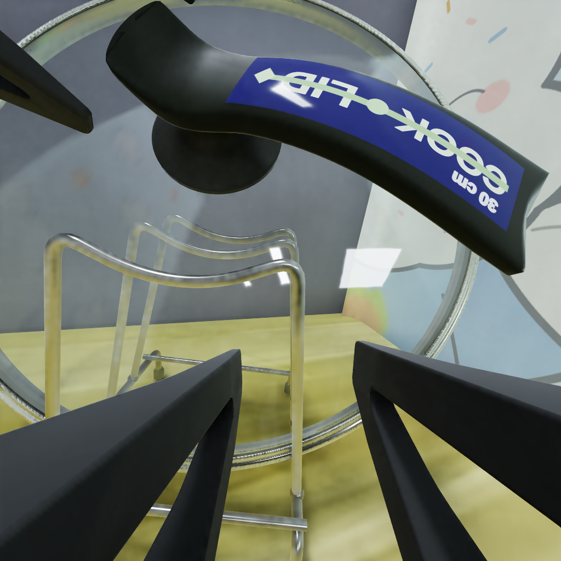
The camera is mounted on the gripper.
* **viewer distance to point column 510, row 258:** 8.0 cm
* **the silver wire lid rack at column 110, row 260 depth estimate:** 8.1 cm
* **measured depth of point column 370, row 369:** 6.3 cm
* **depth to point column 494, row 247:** 8.0 cm
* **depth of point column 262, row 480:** 14.9 cm
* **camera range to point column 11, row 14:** 19.1 cm
